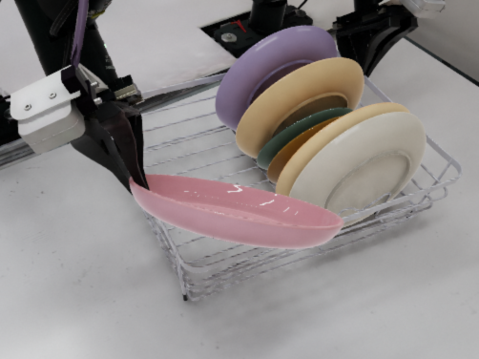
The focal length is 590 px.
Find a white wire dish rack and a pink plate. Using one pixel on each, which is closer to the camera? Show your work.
White wire dish rack: pixel (252, 252), depth ≈ 65.5 cm
Pink plate: pixel (257, 216), depth ≈ 59.2 cm
Depths: 59.2 < 65.5
Answer: pink plate
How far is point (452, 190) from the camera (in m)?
0.89
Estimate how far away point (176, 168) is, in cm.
89.8
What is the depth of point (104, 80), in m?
0.48
